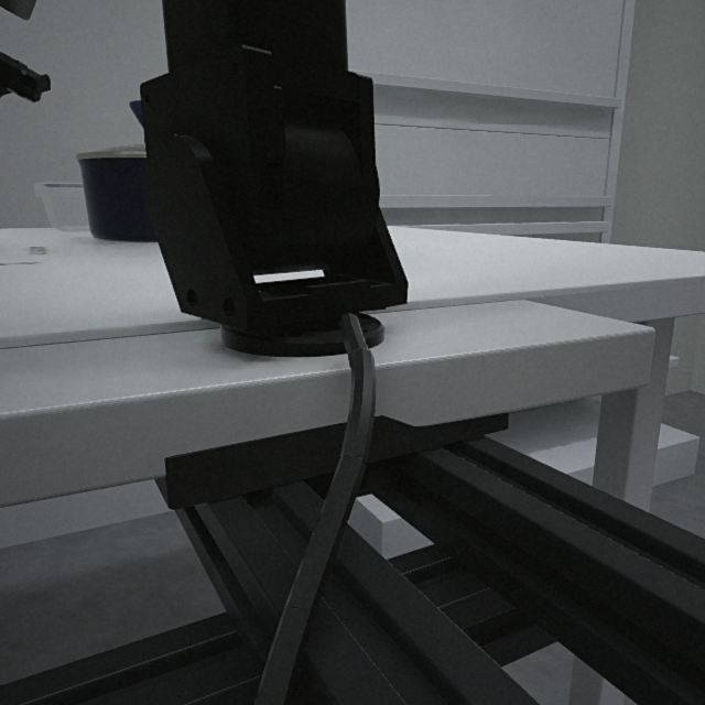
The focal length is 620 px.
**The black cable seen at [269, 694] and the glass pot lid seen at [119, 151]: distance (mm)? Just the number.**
585

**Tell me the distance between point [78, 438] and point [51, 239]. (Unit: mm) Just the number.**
598

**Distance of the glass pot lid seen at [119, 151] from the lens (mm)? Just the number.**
592

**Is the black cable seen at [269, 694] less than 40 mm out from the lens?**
No.

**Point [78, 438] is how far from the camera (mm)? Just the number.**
160

